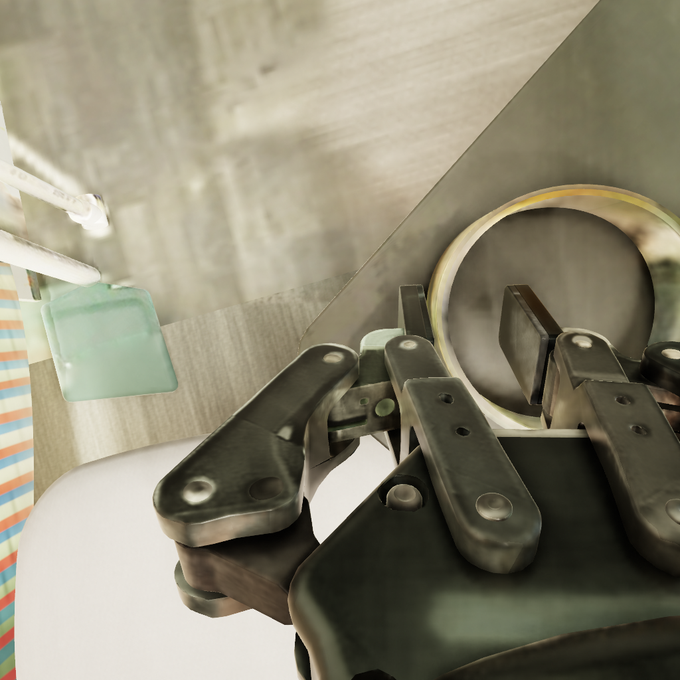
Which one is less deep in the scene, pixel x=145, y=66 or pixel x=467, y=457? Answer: pixel x=467, y=457
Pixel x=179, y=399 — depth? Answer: 95.0 cm
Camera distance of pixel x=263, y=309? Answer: 94.0 cm
